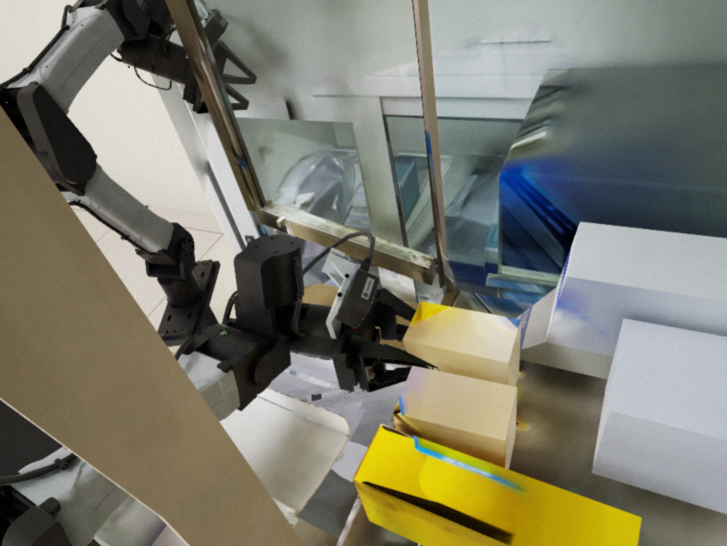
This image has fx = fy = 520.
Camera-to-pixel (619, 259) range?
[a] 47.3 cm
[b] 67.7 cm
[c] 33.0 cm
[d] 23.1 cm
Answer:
a
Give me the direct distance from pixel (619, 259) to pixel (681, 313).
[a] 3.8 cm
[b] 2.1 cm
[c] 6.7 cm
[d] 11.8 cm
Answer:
c
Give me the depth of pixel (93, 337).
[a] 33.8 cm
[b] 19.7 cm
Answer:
b
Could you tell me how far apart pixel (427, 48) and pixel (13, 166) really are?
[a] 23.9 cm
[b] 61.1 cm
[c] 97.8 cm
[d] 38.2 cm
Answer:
d
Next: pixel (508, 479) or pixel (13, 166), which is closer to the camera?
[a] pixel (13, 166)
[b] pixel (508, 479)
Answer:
a
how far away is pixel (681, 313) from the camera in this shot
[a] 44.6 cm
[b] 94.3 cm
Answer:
a
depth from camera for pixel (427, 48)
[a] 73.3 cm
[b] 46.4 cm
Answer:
b
